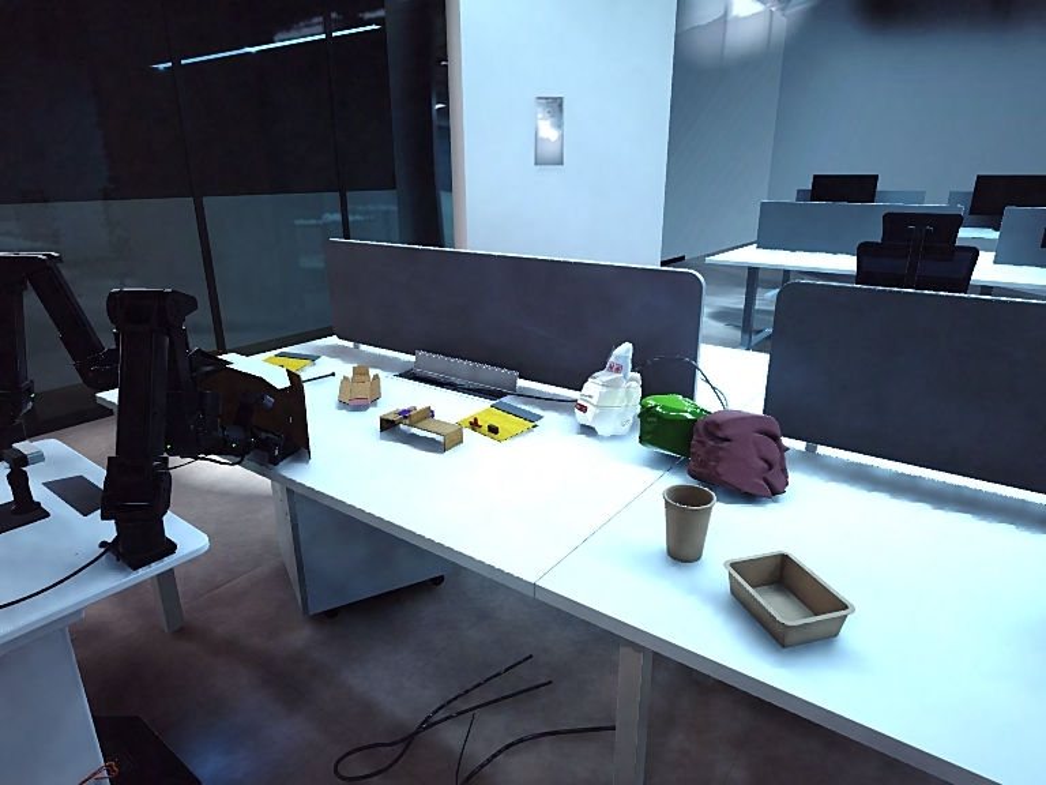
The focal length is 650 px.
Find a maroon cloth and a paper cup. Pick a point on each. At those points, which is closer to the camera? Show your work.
Maroon cloth: pixel (744, 444), depth ≈ 116.0 cm
Paper cup: pixel (692, 521), depth ≈ 93.3 cm
Comparison: 93.3 < 116.0
Closer: paper cup
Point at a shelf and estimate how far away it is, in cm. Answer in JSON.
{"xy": [455, 436], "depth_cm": 136.4}
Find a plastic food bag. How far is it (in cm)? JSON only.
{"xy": [599, 397], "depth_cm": 139.9}
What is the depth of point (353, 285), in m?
2.04
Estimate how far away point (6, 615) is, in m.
0.85
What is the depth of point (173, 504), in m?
2.69
